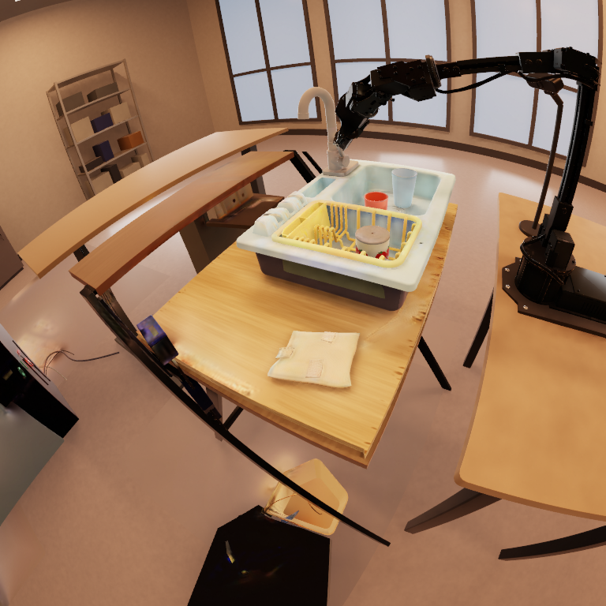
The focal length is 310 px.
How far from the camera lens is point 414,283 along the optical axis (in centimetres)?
32.9

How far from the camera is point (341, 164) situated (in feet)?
1.84

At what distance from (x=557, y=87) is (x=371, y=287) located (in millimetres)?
496

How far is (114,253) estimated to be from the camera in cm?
48.9

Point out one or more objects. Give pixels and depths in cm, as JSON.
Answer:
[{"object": "beige cloth pouch", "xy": [312, 362], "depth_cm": 35.0}, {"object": "yellow dish rack", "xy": [317, 224], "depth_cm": 45.6}, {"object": "light blue cup", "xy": [406, 178], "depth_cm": 52.1}]

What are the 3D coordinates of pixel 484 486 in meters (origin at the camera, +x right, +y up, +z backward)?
(0.191, -0.193, -0.246)

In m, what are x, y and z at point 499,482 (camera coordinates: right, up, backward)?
(0.209, -0.192, -0.244)

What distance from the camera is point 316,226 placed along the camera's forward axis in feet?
1.49

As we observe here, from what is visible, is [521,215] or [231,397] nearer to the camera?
[231,397]

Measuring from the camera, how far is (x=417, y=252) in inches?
14.52

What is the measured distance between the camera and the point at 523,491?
0.747 ft

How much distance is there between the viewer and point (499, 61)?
0.811ft

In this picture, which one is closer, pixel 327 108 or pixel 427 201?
pixel 327 108

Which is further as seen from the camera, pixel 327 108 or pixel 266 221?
pixel 327 108

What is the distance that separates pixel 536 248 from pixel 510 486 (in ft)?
1.17

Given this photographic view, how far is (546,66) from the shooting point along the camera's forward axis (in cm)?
21.2

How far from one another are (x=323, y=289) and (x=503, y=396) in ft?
0.95

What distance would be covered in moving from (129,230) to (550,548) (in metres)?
1.19
